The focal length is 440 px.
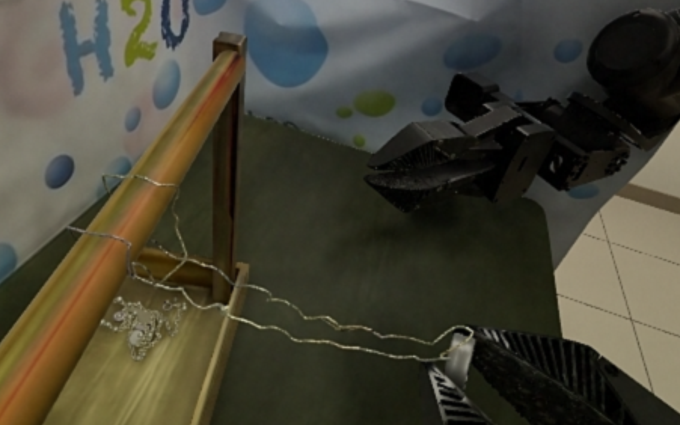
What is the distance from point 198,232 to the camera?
0.468 meters

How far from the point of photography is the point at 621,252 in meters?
1.801

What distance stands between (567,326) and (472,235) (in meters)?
1.131

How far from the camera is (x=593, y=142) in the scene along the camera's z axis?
43.6cm

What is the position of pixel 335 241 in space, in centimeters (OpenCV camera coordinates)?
(-0.6, 3.0, 49.5)

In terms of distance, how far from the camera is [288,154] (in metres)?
0.604

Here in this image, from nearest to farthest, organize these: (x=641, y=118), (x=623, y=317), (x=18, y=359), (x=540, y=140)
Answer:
1. (x=18, y=359)
2. (x=540, y=140)
3. (x=641, y=118)
4. (x=623, y=317)

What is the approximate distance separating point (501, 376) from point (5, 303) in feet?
1.301

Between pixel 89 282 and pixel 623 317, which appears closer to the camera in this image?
pixel 89 282

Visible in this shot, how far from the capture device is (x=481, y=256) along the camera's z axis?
520 mm

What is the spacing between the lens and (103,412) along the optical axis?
0.322 m

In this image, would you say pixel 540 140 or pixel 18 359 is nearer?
pixel 18 359

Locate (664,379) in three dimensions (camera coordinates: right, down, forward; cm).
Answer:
(96.1, 48.4, 138.6)

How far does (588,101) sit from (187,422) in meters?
0.452

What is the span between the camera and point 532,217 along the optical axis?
1.950 feet

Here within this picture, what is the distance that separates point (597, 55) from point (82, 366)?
0.522 meters

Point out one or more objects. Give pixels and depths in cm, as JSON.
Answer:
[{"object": "silver ring pendant", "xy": [459, 353], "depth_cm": 16.5}]

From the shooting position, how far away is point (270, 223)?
498mm
